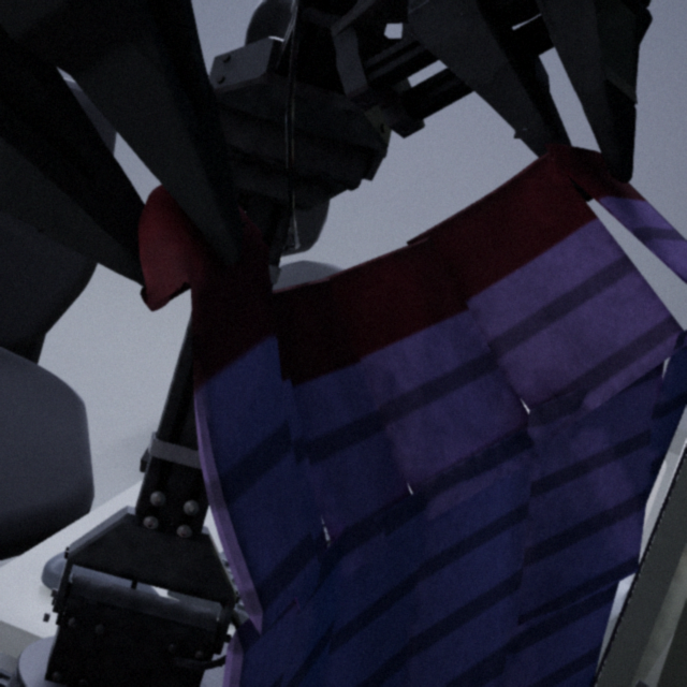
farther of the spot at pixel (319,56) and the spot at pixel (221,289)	spot at pixel (319,56)
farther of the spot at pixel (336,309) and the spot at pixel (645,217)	spot at pixel (645,217)
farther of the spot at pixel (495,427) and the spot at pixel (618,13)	spot at pixel (618,13)
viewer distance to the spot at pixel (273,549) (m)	0.455
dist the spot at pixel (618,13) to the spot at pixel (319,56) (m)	0.290
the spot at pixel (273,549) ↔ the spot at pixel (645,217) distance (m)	0.307
